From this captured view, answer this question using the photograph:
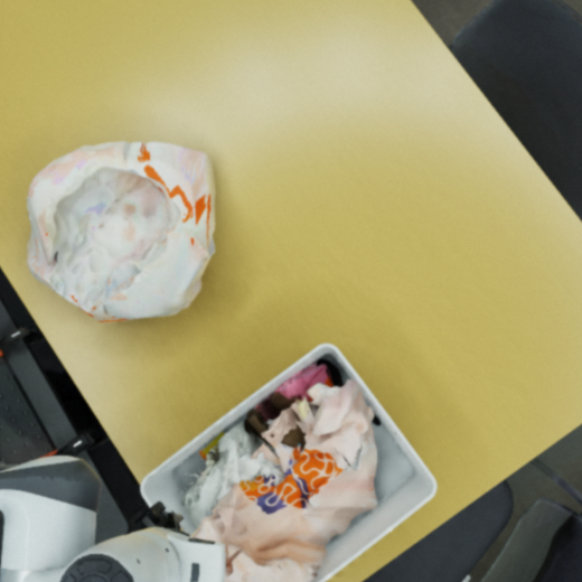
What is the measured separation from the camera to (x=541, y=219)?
4.240 feet

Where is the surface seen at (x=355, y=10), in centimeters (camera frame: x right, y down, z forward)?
(12.1, -52.9, 135.3)

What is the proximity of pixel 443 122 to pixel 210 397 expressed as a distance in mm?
655

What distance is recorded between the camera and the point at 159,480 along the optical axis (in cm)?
122.3

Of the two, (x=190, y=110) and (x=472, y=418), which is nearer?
(x=472, y=418)

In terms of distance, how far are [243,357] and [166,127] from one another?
45.4cm

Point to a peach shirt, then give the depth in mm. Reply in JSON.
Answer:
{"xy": [268, 552], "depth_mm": 1138}

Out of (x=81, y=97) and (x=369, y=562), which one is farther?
(x=81, y=97)

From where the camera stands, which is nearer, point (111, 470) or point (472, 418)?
point (472, 418)

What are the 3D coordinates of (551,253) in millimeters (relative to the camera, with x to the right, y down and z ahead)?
(465, -67, 1286)

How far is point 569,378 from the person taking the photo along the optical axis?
1.265 meters

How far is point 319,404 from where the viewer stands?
1199mm

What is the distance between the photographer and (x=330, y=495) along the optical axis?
46.46 inches

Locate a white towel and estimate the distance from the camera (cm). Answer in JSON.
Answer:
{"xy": [242, 444], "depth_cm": 124.4}

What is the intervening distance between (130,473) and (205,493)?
821 mm

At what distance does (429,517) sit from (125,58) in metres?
1.005

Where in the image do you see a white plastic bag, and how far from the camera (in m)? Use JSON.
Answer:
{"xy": [102, 234], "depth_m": 1.314}

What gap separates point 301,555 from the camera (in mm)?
1162

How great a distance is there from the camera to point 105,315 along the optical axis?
1.239 metres

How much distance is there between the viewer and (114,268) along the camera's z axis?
1.306 metres
